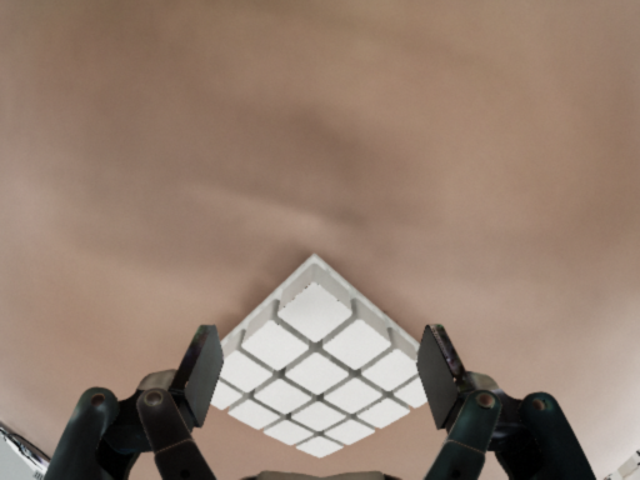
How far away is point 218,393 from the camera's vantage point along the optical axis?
172 millimetres

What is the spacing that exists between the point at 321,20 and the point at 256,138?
6.8 cm

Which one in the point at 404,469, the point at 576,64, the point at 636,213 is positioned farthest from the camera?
the point at 404,469

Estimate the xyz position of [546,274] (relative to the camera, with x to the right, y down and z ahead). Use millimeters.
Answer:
(160, 24, 170)

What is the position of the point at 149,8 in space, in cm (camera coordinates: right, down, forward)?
(-9.2, -12.5, 11.0)

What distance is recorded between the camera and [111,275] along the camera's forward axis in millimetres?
170

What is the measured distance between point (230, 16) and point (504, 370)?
0.310 m

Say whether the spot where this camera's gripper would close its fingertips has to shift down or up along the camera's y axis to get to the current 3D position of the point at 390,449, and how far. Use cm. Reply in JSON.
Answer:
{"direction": "down", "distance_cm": 16.9}

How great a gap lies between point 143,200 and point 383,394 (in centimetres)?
19.1

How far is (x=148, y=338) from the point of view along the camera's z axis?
0.189 meters

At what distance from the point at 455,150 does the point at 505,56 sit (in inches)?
2.53

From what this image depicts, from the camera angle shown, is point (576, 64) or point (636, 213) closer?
point (576, 64)

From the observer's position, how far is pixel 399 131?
139 millimetres

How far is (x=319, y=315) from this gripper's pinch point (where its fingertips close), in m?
0.019

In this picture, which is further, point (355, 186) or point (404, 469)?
point (404, 469)

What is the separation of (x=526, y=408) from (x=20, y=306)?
14.80 inches

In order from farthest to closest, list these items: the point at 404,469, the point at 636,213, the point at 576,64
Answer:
the point at 404,469 → the point at 636,213 → the point at 576,64

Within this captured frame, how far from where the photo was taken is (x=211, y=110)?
135 mm

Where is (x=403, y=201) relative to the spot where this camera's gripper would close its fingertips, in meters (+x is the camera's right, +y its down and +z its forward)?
(0.045, -0.058, 0.024)

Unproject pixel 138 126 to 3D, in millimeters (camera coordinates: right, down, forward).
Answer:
(-99, -62, 136)

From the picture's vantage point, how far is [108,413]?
0.204ft

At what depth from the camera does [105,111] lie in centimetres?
13.1

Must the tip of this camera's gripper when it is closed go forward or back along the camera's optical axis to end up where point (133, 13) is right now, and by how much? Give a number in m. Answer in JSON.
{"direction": "back", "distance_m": 0.018}

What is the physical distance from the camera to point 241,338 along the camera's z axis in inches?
6.63

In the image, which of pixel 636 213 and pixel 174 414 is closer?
pixel 174 414

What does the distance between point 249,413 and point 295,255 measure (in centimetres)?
11.7

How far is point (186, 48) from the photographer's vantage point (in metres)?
0.121
